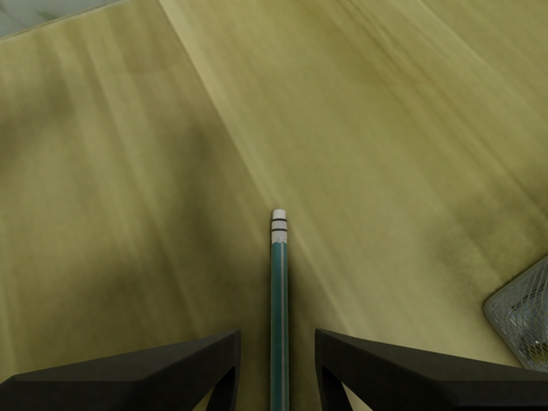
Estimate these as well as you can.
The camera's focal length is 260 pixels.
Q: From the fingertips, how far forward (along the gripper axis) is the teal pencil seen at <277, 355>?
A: About 0.4 inches.
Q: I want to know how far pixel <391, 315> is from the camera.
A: About 4.8 inches.
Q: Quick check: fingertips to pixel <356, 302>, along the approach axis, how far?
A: About 0.9 inches.
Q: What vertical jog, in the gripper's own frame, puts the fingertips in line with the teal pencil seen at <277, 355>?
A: 0.4 inches down.
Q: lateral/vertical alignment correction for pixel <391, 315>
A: 2.1 inches to the right / 0.1 inches up.
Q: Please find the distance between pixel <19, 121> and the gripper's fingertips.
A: About 7.7 inches.
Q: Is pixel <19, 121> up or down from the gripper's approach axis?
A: Up.
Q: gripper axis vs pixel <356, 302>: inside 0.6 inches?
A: No.
